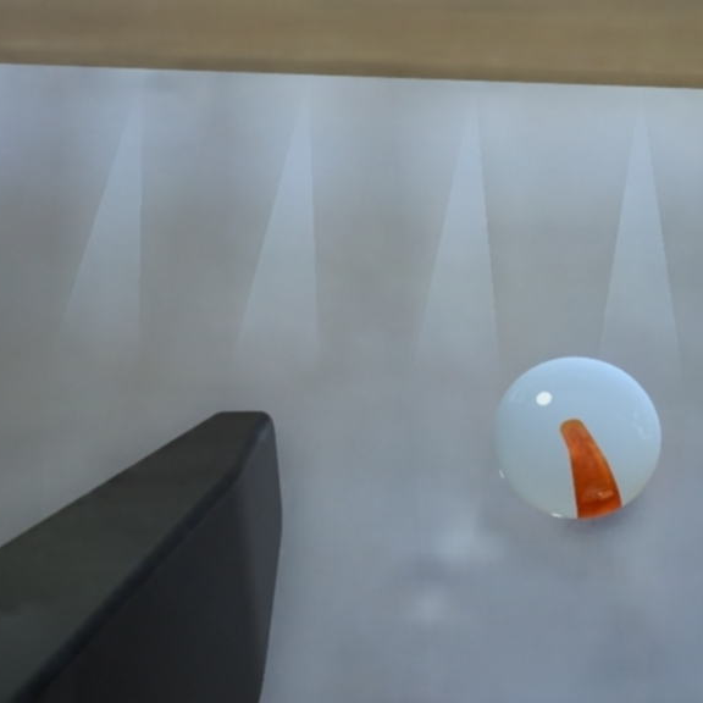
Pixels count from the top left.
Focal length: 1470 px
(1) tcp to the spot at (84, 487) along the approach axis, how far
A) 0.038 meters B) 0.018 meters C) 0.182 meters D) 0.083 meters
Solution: A
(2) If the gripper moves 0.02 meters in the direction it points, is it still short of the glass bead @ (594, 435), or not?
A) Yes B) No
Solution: A
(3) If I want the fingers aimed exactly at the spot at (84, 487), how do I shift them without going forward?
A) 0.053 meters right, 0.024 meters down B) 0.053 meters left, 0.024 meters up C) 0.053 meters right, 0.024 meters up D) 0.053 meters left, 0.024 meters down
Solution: D
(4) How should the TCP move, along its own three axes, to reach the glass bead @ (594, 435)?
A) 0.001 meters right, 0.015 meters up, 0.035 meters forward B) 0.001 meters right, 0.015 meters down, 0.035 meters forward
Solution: B
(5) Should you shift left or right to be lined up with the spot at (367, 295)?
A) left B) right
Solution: A
